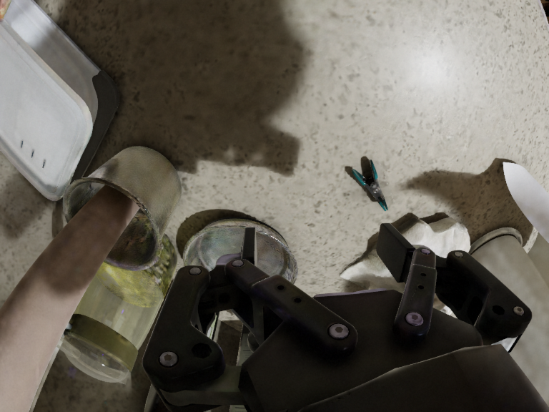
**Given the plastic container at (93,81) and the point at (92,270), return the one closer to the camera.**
point at (92,270)

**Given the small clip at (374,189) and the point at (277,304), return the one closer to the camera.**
point at (277,304)

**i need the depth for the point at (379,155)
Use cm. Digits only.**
23.4

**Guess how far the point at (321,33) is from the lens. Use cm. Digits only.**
17.6

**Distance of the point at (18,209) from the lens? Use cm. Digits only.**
22.9

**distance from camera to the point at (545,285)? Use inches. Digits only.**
7.6

